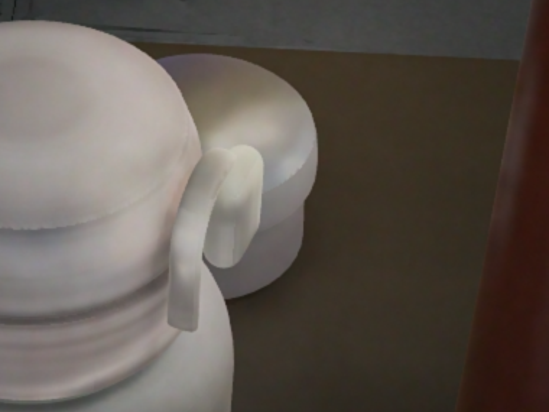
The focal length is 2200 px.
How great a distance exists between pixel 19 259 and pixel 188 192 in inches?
1.29

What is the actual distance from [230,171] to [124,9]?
700 millimetres

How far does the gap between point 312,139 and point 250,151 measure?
0.253 metres

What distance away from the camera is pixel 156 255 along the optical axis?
40.6 centimetres

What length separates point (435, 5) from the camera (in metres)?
1.114

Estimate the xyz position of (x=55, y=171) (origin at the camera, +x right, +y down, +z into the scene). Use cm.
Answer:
(-3.9, -0.6, 39.4)

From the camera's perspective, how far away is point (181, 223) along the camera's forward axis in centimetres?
39.9

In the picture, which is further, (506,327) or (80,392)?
(506,327)

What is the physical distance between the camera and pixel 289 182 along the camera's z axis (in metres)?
0.650

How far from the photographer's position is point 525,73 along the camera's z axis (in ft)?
1.605

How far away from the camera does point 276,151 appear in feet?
2.146

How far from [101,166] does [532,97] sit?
0.126 metres

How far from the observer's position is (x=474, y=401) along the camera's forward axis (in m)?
0.553

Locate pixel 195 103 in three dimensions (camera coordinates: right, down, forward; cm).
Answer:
(-2.4, -3.1, 66.8)

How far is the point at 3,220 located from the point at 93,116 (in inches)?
1.12

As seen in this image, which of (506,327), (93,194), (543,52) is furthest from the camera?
(506,327)

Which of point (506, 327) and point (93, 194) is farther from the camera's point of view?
point (506, 327)

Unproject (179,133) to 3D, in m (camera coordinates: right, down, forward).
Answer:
(-0.018, -0.013, 0.409)

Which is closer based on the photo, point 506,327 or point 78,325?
point 78,325

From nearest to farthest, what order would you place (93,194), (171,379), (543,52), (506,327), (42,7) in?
(93,194) → (171,379) → (543,52) → (506,327) → (42,7)

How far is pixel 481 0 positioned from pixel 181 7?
15.4cm

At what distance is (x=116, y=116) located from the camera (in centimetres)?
40.6

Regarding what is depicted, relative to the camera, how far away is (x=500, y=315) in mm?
526
